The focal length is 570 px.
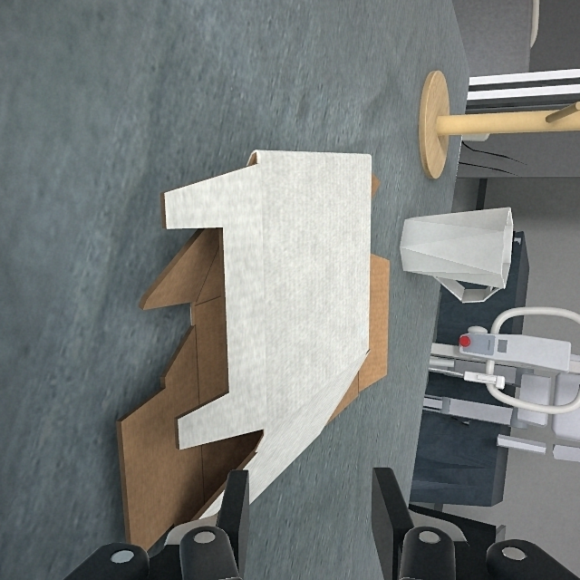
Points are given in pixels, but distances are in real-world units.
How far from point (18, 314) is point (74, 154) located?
62mm

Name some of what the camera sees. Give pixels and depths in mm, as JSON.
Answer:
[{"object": "white cup", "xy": [460, 257], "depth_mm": 565}, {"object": "box", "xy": [231, 396], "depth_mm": 253}]

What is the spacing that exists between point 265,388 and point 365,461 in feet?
1.054

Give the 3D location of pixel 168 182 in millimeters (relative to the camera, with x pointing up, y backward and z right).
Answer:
(49, -260, -55)

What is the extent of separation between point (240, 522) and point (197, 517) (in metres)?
0.127

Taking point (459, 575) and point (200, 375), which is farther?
point (200, 375)

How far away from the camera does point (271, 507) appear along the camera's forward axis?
38.2cm

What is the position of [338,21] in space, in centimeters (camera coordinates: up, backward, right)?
(19.3, -41.2, 3.5)

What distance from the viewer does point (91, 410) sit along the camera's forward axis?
0.755 ft

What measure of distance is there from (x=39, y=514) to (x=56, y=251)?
9.7 centimetres

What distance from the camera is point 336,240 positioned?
332 mm

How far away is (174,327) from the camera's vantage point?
27.3cm

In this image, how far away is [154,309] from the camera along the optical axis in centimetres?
25.9

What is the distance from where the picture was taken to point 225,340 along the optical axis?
0.247 meters

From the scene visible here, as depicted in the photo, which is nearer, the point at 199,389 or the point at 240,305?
the point at 240,305

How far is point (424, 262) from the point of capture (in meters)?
0.589

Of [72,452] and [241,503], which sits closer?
[241,503]

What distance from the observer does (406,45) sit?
0.560 metres
